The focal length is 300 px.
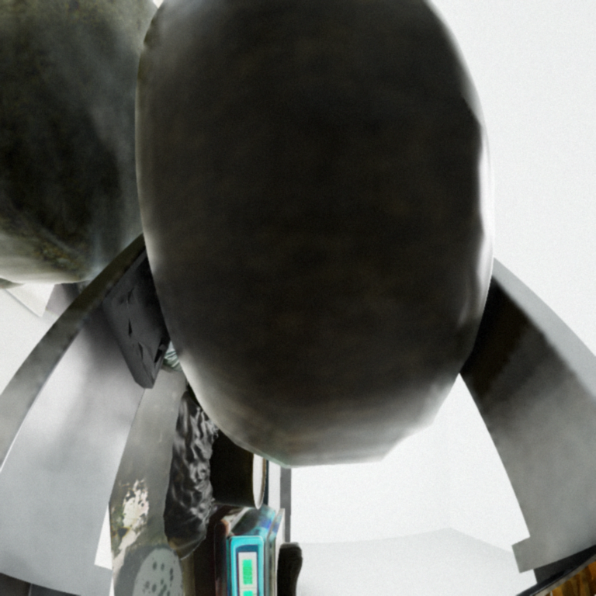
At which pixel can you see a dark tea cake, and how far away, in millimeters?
(343, 122), 27 millimeters

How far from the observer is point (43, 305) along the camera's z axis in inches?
7.37

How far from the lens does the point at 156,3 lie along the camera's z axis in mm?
235

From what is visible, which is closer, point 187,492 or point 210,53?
point 210,53

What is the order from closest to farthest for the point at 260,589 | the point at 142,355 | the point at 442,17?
the point at 442,17, the point at 142,355, the point at 260,589

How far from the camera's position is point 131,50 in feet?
0.354

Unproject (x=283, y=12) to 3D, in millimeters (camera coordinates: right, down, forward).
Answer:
(-2, -34, 24)

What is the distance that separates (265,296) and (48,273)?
0.373 feet

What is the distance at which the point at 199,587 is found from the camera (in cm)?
38.9

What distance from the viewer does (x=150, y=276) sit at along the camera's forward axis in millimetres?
58

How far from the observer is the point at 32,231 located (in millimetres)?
68

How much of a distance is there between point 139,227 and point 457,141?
0.176 m

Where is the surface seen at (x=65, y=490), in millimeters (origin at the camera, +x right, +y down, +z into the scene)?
(-31, 26, 26)

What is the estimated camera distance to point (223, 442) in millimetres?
580

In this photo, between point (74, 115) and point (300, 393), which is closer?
point (300, 393)

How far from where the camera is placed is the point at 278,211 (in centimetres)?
3.0

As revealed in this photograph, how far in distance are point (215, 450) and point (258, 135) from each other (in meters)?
0.655

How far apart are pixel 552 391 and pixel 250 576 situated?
0.650 metres
